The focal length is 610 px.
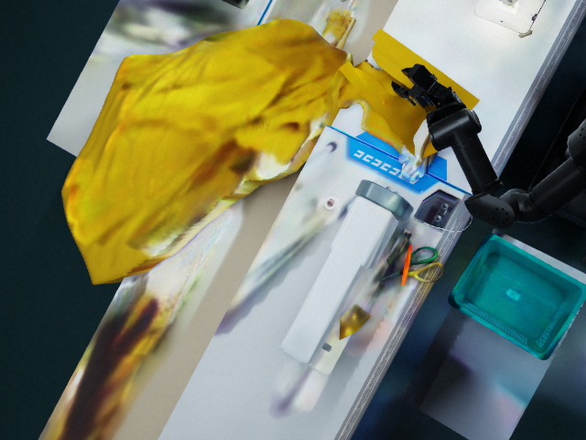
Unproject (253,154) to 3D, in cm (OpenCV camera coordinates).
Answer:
(-13.0, -21.4, 200.2)

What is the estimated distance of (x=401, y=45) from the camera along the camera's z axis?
195.6cm

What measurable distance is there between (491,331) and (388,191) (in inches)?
28.57

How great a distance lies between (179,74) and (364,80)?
61.2 cm

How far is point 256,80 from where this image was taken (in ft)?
6.517

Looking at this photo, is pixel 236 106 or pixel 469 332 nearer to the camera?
pixel 236 106

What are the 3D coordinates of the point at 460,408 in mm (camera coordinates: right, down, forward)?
(566, 637, 2075)

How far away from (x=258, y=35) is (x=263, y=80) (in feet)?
0.644

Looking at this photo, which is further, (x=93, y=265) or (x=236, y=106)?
(x=93, y=265)

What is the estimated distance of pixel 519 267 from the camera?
2076mm

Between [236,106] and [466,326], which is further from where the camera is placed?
[466,326]

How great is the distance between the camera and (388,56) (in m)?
1.962

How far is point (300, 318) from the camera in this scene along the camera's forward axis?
5.592 feet

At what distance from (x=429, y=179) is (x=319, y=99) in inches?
17.42

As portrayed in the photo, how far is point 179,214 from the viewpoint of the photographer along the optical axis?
2.042 meters

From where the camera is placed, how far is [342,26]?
2.156 meters

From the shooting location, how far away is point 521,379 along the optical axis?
2038 mm

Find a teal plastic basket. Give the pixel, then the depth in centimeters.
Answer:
(533, 304), 205.2 centimeters
